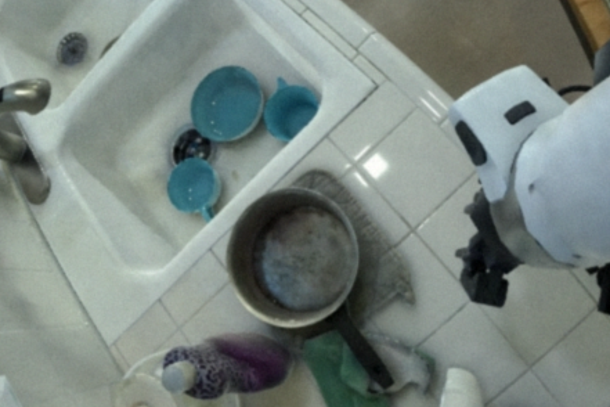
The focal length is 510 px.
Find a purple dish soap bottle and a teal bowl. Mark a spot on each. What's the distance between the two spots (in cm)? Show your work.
Purple dish soap bottle: at (208, 363), depth ~ 47.1 cm
Teal bowl: at (216, 98), depth ~ 95.6 cm
Offset in the image plane ~ 38.2 cm
Depth offset = 95.6 - 47.1 = 48.5 cm
Total distance = sqrt(offset in the image plane**2 + depth offset**2) = sqrt(38.2**2 + 48.5**2) = 61.7 cm
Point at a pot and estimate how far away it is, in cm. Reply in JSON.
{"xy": [318, 262], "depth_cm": 63.5}
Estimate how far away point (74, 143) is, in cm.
89.5
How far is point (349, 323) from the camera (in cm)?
57.2
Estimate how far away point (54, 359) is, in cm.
65.4
